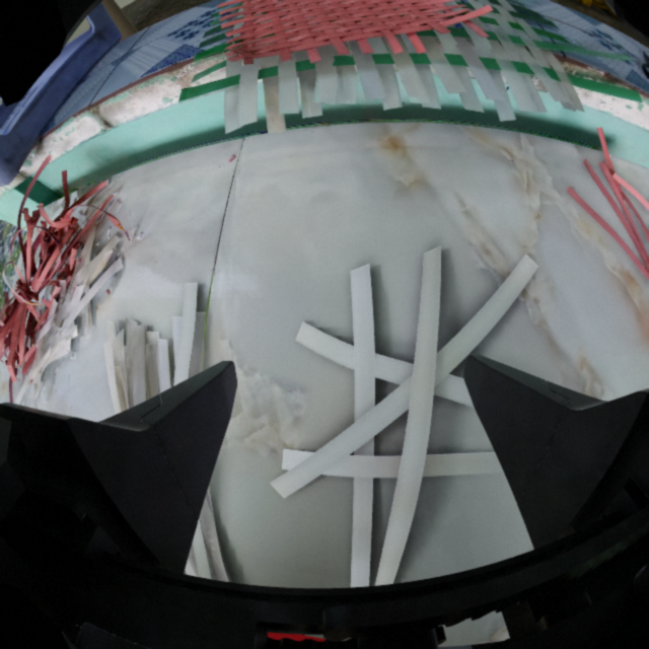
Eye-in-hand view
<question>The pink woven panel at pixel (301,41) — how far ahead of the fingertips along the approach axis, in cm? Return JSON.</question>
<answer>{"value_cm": 19.1}</answer>
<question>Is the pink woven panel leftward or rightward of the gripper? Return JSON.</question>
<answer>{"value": "left"}</answer>
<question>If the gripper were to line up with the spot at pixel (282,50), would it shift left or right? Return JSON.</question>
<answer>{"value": "left"}</answer>
